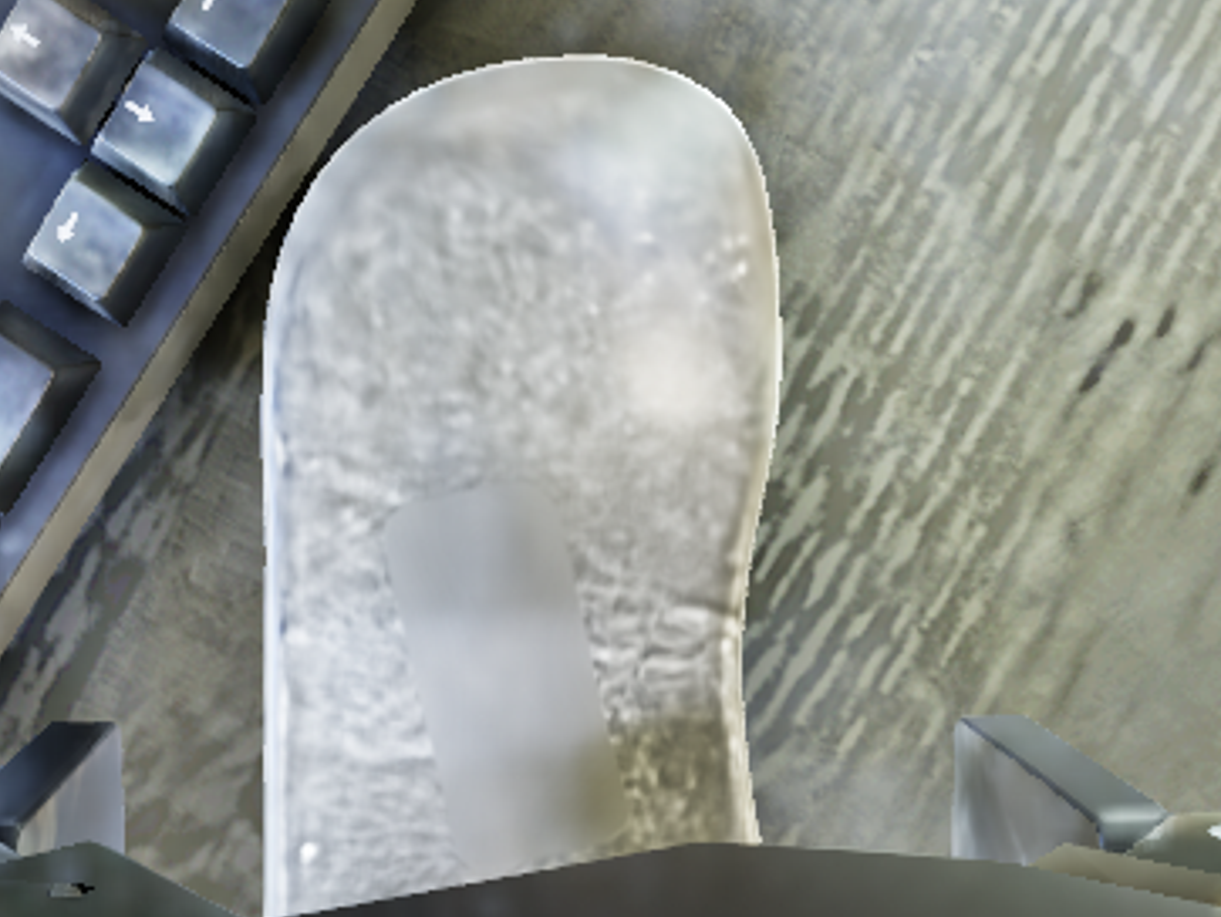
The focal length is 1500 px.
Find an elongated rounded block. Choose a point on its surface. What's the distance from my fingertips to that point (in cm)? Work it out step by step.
Where the fingertips would meet: pixel (532, 787), depth ≈ 16.8 cm
Elongated rounded block: pixel (517, 692), depth ≈ 19.7 cm
Ahead = object depth − fingertip depth = 19.7 − 16.8 = 2.9 cm
Right of the fingertips ≈ -0.1 cm
Down from the fingertips ≈ -0.6 cm
Total distance = √(ahead² + right² + down²) = √(2.9² + (-0.1)² + (-0.6)²) = 3.0 cm
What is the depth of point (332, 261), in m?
0.199
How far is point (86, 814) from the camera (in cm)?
14.0
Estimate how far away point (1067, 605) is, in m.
0.238
